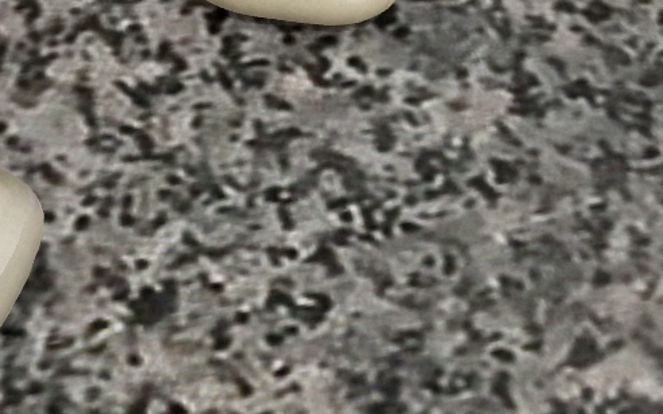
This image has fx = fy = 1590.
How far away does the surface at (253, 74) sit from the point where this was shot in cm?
39 centimetres.

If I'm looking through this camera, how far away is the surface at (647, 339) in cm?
34 centimetres.

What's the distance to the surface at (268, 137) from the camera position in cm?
37 centimetres.

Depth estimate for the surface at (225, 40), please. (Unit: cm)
39 centimetres.

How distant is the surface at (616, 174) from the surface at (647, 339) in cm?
4 centimetres.

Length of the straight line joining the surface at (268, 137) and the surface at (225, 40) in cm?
3 centimetres.

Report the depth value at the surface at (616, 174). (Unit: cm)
36 centimetres.

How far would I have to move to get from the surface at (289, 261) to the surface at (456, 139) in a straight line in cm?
5 centimetres.

